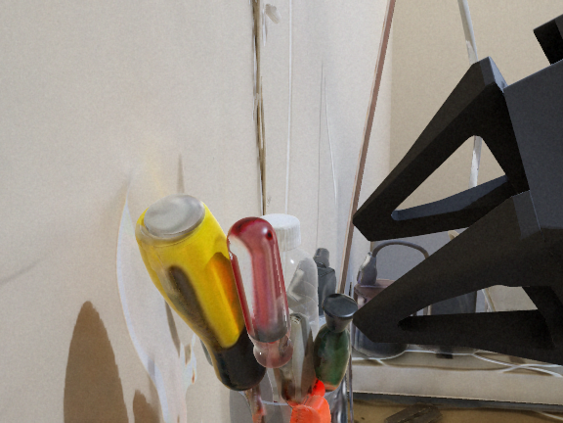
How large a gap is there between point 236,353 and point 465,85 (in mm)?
156

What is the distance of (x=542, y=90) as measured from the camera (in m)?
0.212

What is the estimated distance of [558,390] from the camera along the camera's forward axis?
20.76 inches

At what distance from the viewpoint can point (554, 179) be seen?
18.8cm

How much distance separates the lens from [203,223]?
0.266 metres

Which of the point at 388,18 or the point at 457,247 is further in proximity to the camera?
the point at 388,18

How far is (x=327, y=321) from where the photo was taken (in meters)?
0.336

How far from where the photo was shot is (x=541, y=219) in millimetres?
180

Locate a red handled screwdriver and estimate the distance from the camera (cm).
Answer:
[262,309], 28.4 cm

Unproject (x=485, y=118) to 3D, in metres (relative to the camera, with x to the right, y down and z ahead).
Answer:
(0.070, -0.032, 0.237)

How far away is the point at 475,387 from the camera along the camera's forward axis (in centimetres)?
53.7

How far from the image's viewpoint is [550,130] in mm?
202

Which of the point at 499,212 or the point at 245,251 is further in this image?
the point at 245,251

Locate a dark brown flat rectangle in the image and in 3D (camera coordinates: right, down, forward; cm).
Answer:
[415,406], at (10.4, 15.1, 53.6)

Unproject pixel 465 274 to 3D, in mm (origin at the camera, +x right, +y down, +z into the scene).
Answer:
(52, 18, 196)

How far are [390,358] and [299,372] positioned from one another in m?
0.237

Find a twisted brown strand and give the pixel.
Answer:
(257,20)

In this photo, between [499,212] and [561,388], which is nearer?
[499,212]

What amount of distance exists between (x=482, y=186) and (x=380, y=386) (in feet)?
1.030

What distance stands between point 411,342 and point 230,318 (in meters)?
0.089
